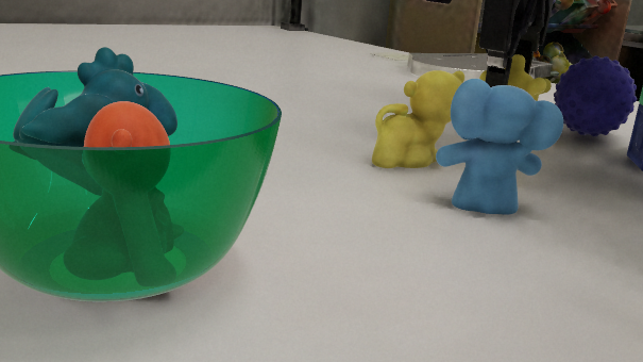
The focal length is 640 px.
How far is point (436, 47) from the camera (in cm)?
162.2
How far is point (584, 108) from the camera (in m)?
0.661
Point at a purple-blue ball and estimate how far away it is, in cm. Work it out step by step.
Pixel: (606, 96)
Edges: (579, 61), (612, 129)
Size in the image = sqrt((612 - 579)**2 + (129 - 61)**2) = 76 px
True size ~ 8.0 cm
Distance from the camera = focal length * true size / size in the image = 640 * 8.0 / 76 = 67.4 cm
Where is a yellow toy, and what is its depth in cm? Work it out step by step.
Pixel: (432, 107)
Edges: (398, 167), (428, 71)
Size in the image = sqrt((428 - 398)**2 + (167 - 71)**2) = 101 px
True size ~ 8.1 cm
Distance from the camera = focal length * true size / size in the image = 640 * 8.1 / 101 = 51.3 cm
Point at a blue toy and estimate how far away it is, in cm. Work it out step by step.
Pixel: (498, 112)
Edges: (478, 211), (515, 87)
Size in the image = sqrt((515 - 478)**2 + (211 - 87)**2) = 129 px
True size ~ 8.7 cm
Distance from the camera = focal length * true size / size in the image = 640 * 8.7 / 129 = 43.2 cm
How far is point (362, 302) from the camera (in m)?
0.308
